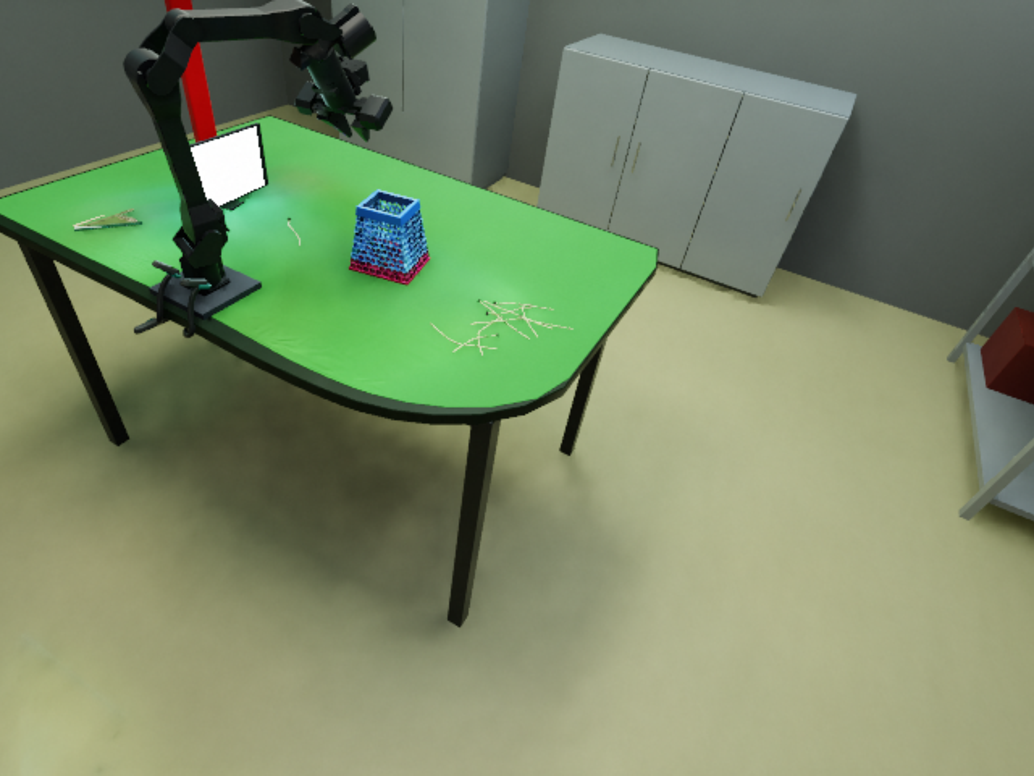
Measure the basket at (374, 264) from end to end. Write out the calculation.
Physical size ≈ 17.1 cm
Opposite edges: (381, 277), (402, 195)
Apparent size = sqrt((402 - 381)^2 + (277 - 195)^2) = 85 px
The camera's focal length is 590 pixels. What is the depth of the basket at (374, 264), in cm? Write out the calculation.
Distance from the camera = focal length * physical size / apparent size = 590 * 17.1 / 85 = 118.7 cm
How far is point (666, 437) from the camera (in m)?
2.073
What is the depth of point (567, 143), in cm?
283.0
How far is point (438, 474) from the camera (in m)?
1.838
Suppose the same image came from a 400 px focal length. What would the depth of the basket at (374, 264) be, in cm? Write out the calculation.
Distance from the camera = focal length * physical size / apparent size = 400 * 17.1 / 85 = 80.5 cm
